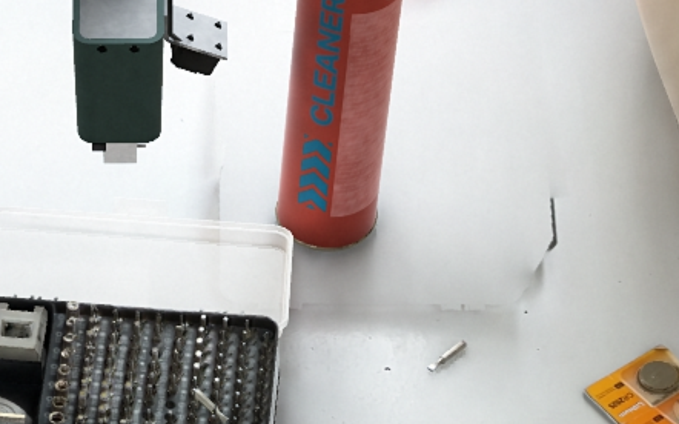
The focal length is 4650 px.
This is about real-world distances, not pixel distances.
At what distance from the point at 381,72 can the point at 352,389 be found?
0.168m

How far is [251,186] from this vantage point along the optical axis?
253.8cm

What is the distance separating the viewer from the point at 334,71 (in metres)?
2.401

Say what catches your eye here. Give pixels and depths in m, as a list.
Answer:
- black screwdriver bit case (151, 298): 2.459 m

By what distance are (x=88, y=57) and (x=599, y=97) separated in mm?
388

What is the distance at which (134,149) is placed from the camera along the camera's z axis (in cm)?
246.0

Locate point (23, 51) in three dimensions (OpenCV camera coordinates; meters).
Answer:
(-0.177, -0.090, 2.605)

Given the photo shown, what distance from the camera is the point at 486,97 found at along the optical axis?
2.591m

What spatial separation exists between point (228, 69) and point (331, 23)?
0.762ft

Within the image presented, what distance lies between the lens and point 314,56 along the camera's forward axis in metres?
2.400

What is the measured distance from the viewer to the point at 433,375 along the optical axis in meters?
2.446

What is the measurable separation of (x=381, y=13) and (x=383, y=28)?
0.013 meters

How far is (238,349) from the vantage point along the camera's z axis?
2401mm

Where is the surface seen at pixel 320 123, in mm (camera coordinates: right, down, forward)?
(-10, -46, 2432)

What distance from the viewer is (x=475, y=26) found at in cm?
263.1
